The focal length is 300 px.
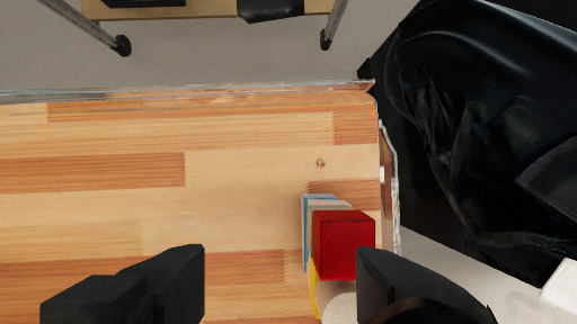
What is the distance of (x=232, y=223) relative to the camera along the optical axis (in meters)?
0.266

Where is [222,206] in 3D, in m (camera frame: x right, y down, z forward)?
(-0.058, 0.039, 0.265)

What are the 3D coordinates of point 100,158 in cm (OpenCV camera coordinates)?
(-16.5, -0.3, 26.3)

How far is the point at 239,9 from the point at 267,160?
0.500 feet

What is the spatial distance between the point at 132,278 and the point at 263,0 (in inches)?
11.46

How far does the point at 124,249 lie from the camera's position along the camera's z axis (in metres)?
0.264

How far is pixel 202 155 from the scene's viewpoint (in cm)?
26.5

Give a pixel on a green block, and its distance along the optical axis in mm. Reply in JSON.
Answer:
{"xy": [311, 232], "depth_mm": 180}

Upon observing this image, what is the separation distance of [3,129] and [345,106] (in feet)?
0.983

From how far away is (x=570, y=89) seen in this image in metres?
0.289

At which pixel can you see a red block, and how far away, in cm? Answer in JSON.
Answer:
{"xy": [355, 227], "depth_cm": 15.1}

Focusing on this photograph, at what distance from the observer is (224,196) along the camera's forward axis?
10.44 inches

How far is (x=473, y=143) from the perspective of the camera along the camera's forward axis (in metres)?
0.323

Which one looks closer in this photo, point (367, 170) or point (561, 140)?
point (367, 170)

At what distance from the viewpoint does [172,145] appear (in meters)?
0.264

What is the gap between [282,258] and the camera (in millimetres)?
267

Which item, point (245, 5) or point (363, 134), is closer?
point (363, 134)

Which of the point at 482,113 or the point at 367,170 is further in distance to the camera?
the point at 482,113

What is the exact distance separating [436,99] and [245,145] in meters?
0.258
